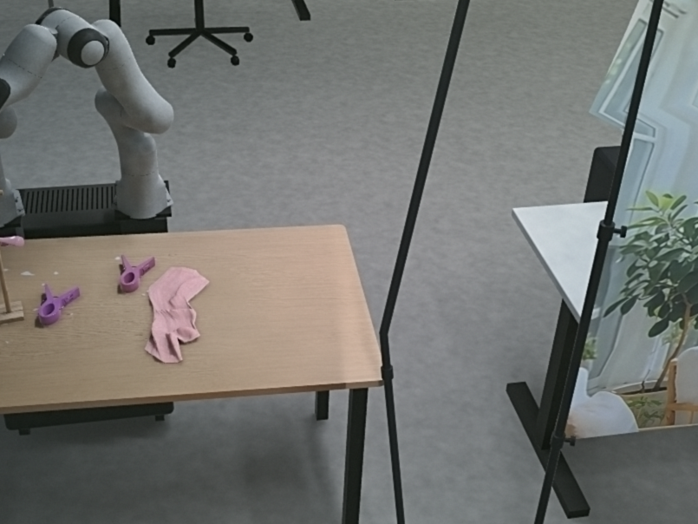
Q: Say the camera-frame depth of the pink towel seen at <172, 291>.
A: 2.70 m
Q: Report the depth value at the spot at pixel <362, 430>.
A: 2.59 m
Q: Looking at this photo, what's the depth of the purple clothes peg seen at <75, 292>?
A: 2.65 m
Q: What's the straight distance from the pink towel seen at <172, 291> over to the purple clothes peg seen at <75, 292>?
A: 0.26 m
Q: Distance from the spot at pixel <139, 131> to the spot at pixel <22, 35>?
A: 0.51 m
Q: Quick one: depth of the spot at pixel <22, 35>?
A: 2.48 m
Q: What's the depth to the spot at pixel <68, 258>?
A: 2.81 m
